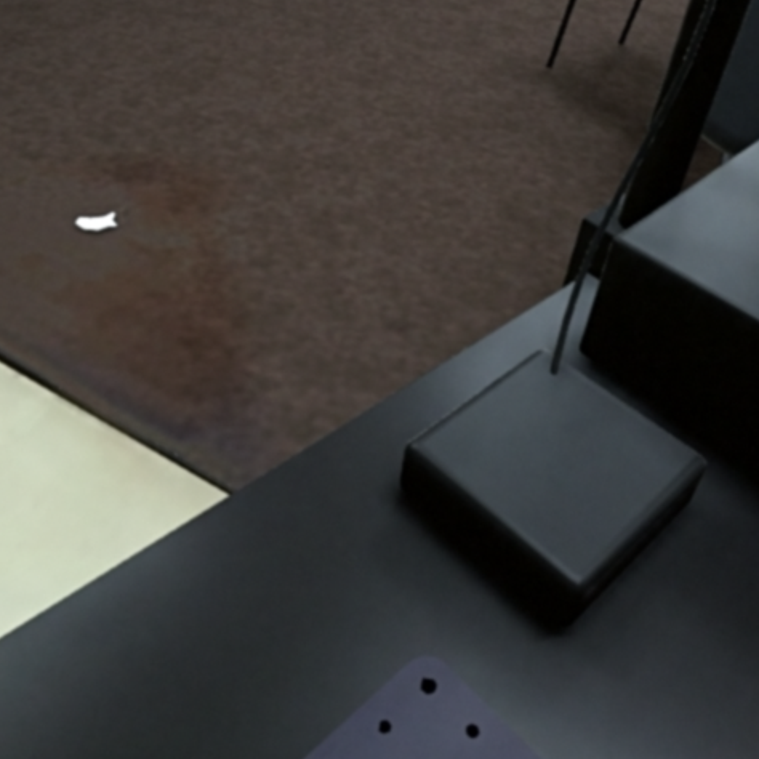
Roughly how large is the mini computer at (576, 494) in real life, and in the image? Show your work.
True span ~ 11.4 cm
Opposite edges: (467, 398), (641, 552)
Span in the image = sqrt((641 - 467)**2 + (552 - 398)**2) = 232 px
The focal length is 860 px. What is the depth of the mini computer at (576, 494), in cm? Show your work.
Distance from the camera = focal length * true span / span in the image = 860 * 11.4 / 232 = 42.3 cm
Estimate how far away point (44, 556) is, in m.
1.348
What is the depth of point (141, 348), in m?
1.693
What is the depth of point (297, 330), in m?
1.773
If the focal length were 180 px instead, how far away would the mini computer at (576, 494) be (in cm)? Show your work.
Distance from the camera = focal length * true span / span in the image = 180 * 11.4 / 232 = 8.8 cm
